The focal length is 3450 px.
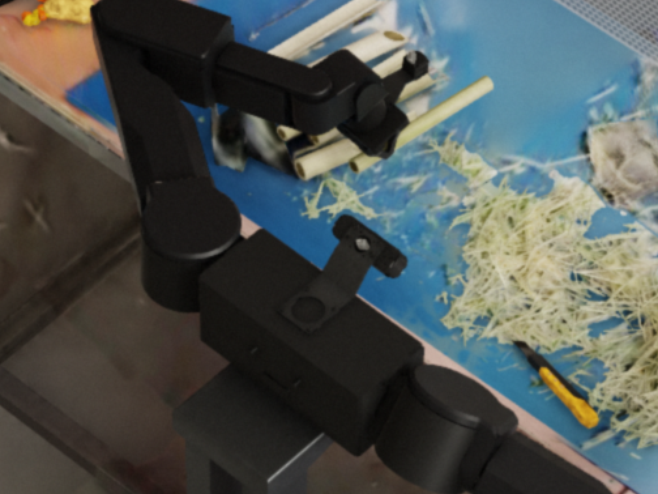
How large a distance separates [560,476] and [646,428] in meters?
0.381

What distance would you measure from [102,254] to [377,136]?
3.873 ft

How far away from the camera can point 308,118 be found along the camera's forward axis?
14.113 feet

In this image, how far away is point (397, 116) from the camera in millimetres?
4395

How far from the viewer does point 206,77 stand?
432.3 centimetres

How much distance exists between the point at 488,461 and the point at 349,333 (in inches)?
8.78

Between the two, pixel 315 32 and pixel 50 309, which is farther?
pixel 50 309

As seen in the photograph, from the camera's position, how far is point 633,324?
14.402ft

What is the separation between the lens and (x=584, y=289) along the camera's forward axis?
14.537 ft

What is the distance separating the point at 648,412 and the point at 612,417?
4.5 cm

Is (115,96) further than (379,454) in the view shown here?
Yes

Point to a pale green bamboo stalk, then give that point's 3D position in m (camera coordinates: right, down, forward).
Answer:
(469,92), at (0.185, -0.204, 4.548)

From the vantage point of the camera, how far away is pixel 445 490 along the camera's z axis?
396.7 centimetres

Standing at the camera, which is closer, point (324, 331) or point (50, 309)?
point (324, 331)

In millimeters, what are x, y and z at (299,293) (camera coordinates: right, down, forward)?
(-34, 54, 4047)

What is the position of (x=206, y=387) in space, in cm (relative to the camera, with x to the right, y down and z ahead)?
(-14.5, 16.7, 410.5)

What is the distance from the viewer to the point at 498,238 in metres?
4.485

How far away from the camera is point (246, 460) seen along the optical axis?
4.037 metres
